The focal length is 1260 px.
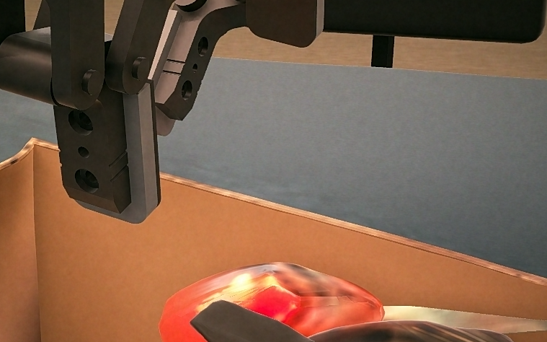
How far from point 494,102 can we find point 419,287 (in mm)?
592

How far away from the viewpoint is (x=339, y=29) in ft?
5.687

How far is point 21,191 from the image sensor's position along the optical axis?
442 millimetres

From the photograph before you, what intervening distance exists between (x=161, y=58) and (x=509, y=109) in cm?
58.1

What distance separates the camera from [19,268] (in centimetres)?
45.4

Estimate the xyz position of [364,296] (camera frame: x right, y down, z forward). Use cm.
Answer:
(2.7, 3.7, 36.8)

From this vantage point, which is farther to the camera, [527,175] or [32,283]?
[527,175]

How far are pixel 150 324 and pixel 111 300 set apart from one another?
1.8 cm

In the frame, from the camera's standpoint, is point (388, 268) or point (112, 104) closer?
point (112, 104)

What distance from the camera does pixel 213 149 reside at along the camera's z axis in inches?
33.68

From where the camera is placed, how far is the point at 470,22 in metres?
1.707

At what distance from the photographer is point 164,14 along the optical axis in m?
0.274

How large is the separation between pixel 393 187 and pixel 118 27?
55.4 centimetres

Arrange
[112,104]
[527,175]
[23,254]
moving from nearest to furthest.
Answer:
[112,104] → [23,254] → [527,175]

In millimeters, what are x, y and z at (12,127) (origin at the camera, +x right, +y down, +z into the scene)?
(-183, -31, 882)

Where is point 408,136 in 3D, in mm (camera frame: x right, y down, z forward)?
(95, -24, 889)

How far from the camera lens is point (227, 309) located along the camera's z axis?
34.9 centimetres

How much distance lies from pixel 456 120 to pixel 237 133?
0.164m

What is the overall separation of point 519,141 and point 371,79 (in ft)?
0.517

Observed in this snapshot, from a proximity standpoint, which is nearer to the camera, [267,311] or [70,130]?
[70,130]

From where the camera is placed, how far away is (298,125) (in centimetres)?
90.2

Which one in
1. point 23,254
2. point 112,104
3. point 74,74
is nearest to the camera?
point 74,74

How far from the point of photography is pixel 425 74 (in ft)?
3.332
